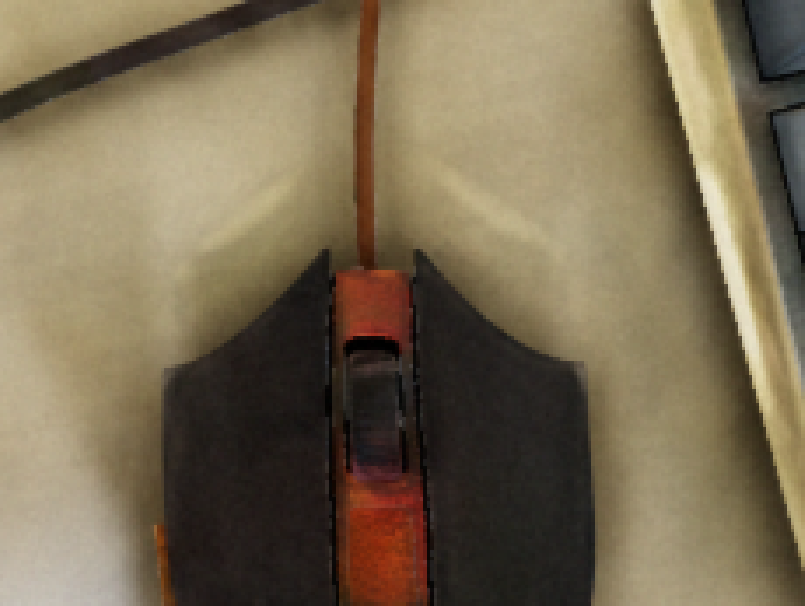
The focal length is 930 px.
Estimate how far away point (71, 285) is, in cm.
16.7
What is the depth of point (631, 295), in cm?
16.7
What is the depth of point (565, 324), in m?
0.167
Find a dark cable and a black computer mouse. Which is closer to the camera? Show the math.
Dark cable: pixel (232, 22), depth: about 16.5 cm
Black computer mouse: pixel (348, 523), depth: about 13.5 cm
Compare the depths: 13.5 < 16.5
Answer: black computer mouse
